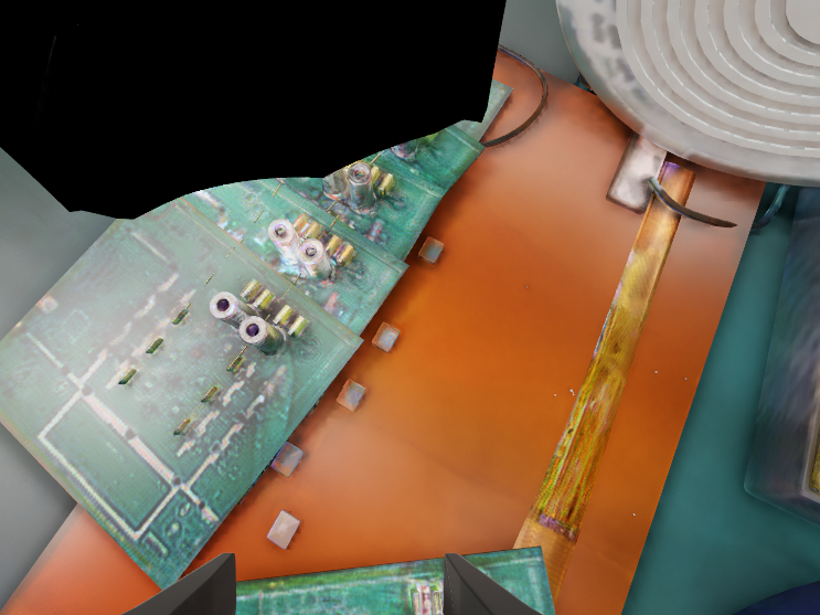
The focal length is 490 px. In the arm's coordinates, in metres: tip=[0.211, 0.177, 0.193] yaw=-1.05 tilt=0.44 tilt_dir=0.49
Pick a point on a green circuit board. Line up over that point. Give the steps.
Green circuit board: pixel (85, 403)
Going straight down, the gripper lands at: (344, 522)
Error right in the picture ≈ -0.109 m
Error up in the picture ≈ 0.047 m
Picture right, in the arm's axes = (cos(yaw), sin(yaw)) = (cos(-1.05), sin(-1.05)) = (0.498, -0.867)
Picture up, in the arm's axes = (-sin(yaw), cos(yaw)) = (0.867, 0.498)
Move = error right * picture right + error up * picture up = -0.109 * (0.498, -0.867) + 0.047 * (0.867, 0.498) = (-0.014, 0.118) m
New position = tip + move = (0.211, 0.177) + (-0.014, 0.118) = (0.197, 0.295) m
Length of the move = sqrt((-0.014)^2 + 0.118^2) = 0.119 m
Lined up before moving (within 0.02 m)? 0.119 >= 0.02, so no
